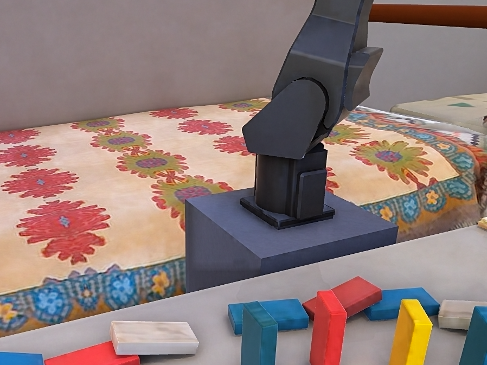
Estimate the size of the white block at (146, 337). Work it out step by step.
Real size: about 4.5 cm
Edges: (111, 337), (196, 337)
Size in the image = 196 - 111 = 85 px
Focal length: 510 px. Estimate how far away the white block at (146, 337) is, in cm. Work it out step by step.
Distance = focal length * real size / size in the image = 510 * 4.5 / 85 = 27.0 cm
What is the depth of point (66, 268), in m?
0.568
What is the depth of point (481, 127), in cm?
108.3
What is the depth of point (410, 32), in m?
1.727
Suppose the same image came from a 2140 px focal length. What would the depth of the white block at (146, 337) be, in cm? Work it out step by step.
Distance = focal length * real size / size in the image = 2140 * 4.5 / 85 = 113.3 cm
